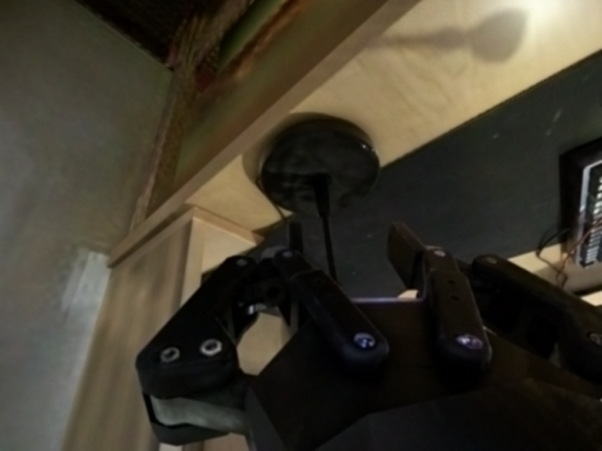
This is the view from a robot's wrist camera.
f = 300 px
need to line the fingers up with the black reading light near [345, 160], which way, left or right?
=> For the black reading light near [345, 160], it's right.
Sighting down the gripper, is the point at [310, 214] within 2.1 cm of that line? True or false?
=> False.
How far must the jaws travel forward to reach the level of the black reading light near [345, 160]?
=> Close to 12.1 cm.
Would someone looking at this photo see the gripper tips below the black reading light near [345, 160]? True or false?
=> True.
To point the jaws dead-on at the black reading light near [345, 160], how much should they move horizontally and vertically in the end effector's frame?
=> Go 2.1 cm right and 2.2 cm up.
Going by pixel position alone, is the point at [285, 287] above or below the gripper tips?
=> The point at [285, 287] appears below the gripper tips in the photo.
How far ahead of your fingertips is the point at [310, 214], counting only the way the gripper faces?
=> Around 16.8 cm to go.
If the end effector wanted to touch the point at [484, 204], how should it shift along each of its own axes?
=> Move 22.8 cm right, 5.2 cm down and 21.0 cm forward.
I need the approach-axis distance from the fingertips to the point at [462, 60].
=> Close to 9.8 cm.
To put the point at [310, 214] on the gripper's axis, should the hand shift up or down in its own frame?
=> Move the gripper down.
